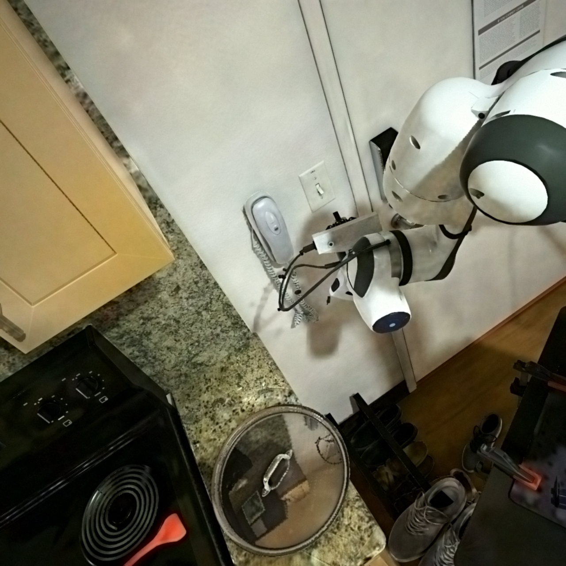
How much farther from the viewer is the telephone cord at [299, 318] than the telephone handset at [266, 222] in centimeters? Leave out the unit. 29.5
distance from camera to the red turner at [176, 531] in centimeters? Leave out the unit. 90.0
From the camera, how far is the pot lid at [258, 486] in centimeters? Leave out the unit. 95.6
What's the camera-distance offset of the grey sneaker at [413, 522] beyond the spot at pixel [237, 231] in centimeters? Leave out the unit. 21.2
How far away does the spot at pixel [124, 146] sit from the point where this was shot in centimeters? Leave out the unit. 82.7
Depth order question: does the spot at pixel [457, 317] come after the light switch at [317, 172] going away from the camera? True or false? true
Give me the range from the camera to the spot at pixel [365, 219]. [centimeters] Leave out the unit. 85.7
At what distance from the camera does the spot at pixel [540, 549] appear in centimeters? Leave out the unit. 73.7
